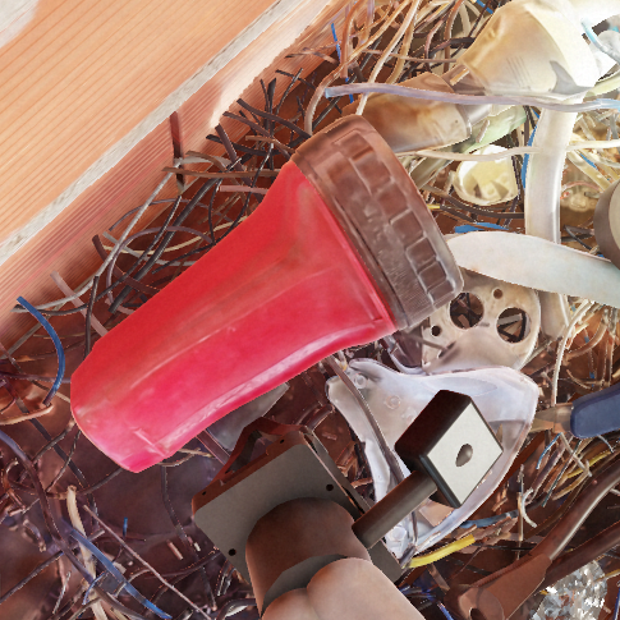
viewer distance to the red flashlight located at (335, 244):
19 inches
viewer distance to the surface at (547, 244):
24 inches
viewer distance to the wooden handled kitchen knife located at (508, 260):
24 inches
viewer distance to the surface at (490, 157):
23 inches
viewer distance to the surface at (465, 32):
26 inches
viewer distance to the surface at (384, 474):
24 inches
